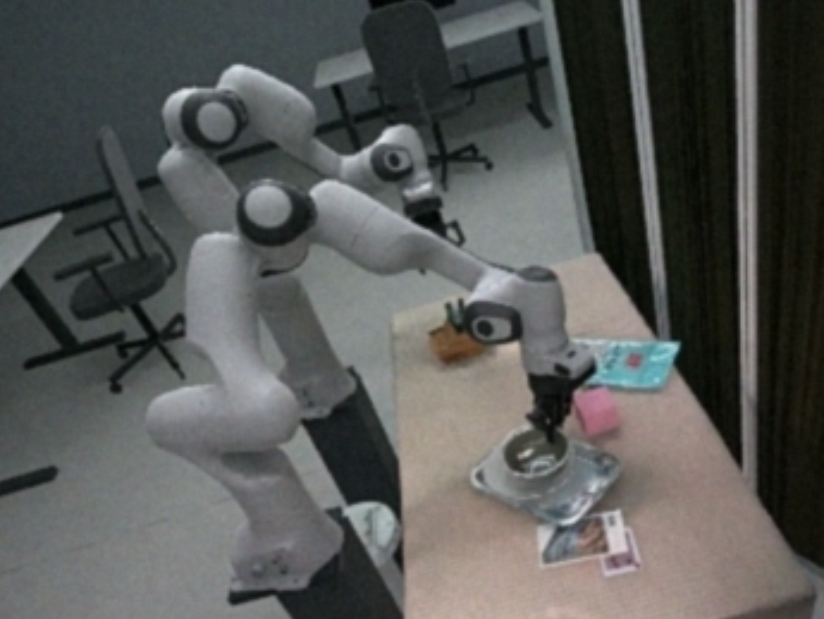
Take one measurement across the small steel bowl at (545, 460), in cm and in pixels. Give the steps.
Real size: about 12.9 cm
Edges: (501, 452), (568, 458)
Apparent size = sqrt((568 - 501)^2 + (458 - 452)^2) = 67 px
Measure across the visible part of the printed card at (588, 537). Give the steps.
Real size: about 14.5 cm
Edges: (539, 547), (623, 530)
Apparent size = sqrt((623 - 539)^2 + (547 - 530)^2) = 86 px
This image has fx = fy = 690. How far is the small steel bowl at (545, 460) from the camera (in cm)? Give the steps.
Depth = focal length * real size / apparent size = 690 * 12.9 / 67 = 132.9 cm
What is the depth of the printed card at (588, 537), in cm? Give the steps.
Depth = focal length * real size / apparent size = 690 * 14.5 / 86 = 116.3 cm
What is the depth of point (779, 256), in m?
1.328
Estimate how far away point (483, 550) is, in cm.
122.2
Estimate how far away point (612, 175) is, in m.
2.076
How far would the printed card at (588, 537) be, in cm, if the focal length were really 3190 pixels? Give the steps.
Depth = focal length * real size / apparent size = 3190 * 14.5 / 86 = 537.8 cm
